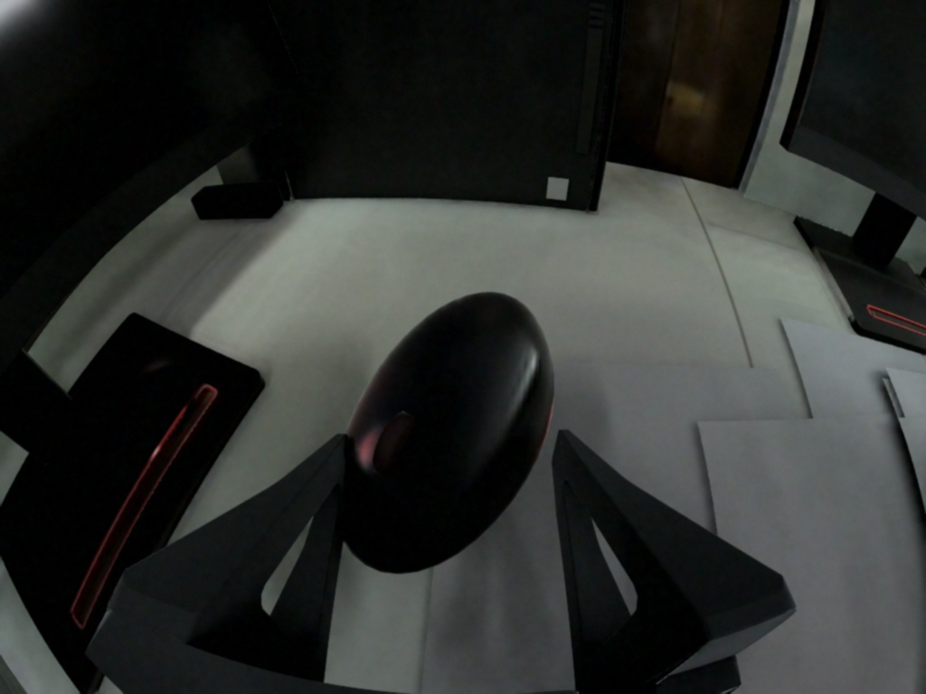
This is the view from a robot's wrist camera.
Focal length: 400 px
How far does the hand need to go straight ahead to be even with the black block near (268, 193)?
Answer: Around 260 millimeters
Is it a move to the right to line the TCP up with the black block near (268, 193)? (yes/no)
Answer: No
